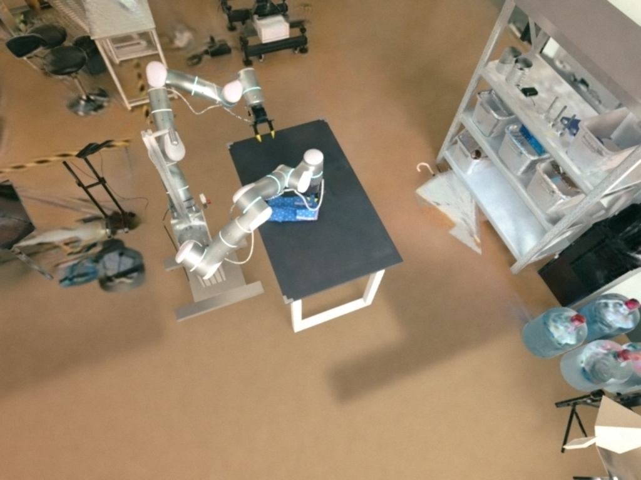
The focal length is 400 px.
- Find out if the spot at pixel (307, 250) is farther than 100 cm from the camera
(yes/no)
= Yes.
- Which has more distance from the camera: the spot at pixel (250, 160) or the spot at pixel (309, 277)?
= spot at pixel (250, 160)
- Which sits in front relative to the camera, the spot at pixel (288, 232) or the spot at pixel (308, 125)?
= spot at pixel (288, 232)
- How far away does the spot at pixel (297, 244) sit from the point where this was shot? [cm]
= 223
